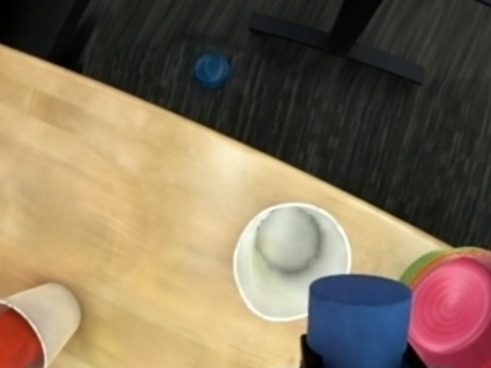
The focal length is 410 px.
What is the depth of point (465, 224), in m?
1.363
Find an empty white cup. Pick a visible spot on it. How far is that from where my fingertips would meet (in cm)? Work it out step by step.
Where the fingertips would meet: at (350, 353), depth ≈ 16.2 cm
Empty white cup: at (306, 251), depth ≈ 34.9 cm
Ahead = object depth − fingertip depth = 34.9 − 16.2 = 18.7 cm
Right of the fingertips ≈ -0.7 cm
Down from the fingertips ≈ -3.5 cm
Distance = √(ahead² + right² + down²) = √(18.7² + (-0.7)² + (-3.5)²) = 19.0 cm
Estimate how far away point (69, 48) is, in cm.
126.6
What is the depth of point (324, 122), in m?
1.310
